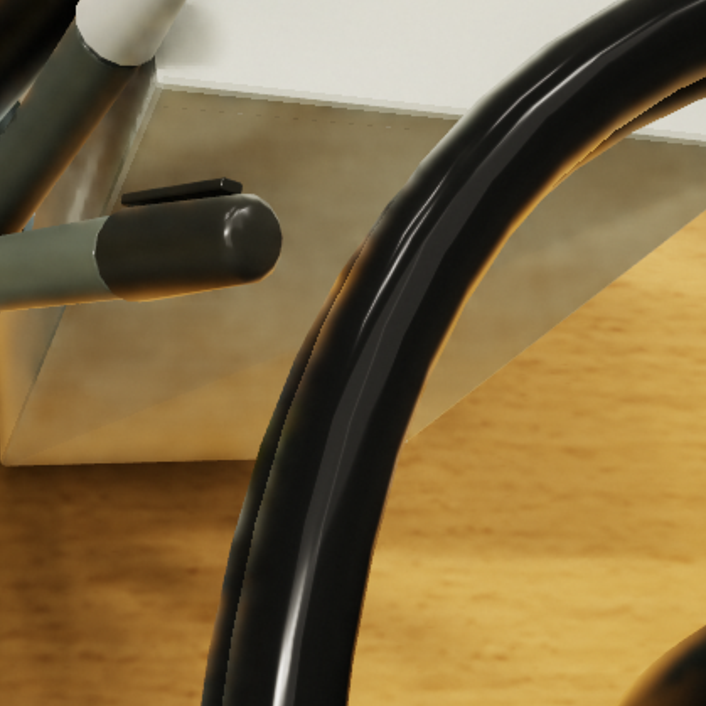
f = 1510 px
is the spot at (105, 558) further away than 7 inches from cam
Write 1 for yes and 0 for no.
1
is the spot at (7, 440) further away than 20 inches from cam
Write 1 for yes and 0 for no.
0
is the spot at (208, 597) further away than 5.6 inches from cam
Write 1 for yes and 0 for no.
1
is the spot at (110, 135) further away than 3.8 inches from cam
Write 1 for yes and 0 for no.
1
is the spot at (331, 543) further away than 2 inches from cam
Write 1 for yes and 0 for no.
1
is the spot at (64, 634) further away than 7 inches from cam
Write 1 for yes and 0 for no.
1
